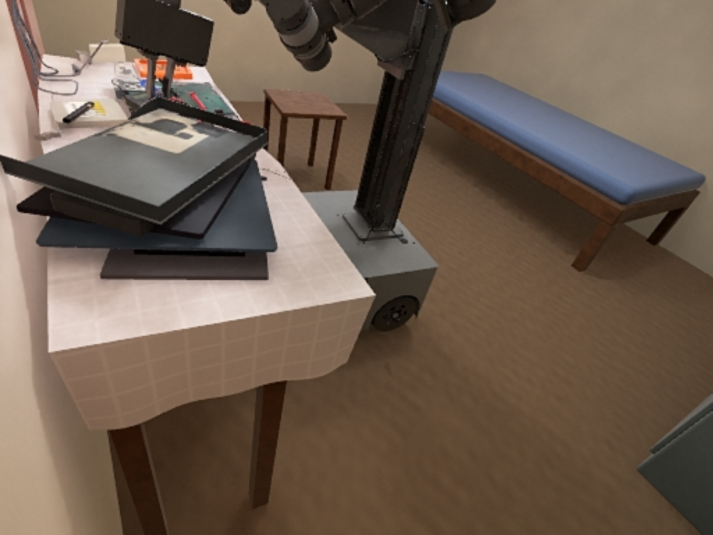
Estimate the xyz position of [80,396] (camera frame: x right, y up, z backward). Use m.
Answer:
(-0.332, -0.154, -0.483)

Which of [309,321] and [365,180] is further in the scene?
[365,180]

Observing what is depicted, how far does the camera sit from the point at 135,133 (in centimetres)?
67.7

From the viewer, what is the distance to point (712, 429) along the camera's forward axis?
111.2 cm

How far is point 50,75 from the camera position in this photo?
97.6 cm

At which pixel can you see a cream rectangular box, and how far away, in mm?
[110, 56], 1142 mm

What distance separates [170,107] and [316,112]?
4.556 ft

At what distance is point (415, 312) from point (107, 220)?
4.017 ft

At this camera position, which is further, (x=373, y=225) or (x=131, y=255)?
(x=373, y=225)

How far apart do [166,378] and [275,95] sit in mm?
1924

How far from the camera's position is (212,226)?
1.925 feet

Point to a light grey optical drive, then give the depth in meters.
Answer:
(107, 112), 0.862 meters

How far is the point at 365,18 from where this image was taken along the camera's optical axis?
907mm

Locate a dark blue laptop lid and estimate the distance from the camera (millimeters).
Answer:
[244,212], 629 millimeters

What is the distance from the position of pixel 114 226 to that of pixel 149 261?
0.199 feet

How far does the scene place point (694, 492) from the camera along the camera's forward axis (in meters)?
1.180

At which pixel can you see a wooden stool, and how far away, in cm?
(304,103), 211.6 cm

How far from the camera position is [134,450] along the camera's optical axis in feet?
2.132

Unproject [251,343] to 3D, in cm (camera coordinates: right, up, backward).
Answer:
(-14.4, -10.4, -55.1)

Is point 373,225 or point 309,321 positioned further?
point 373,225

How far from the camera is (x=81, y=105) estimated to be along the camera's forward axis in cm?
86.3
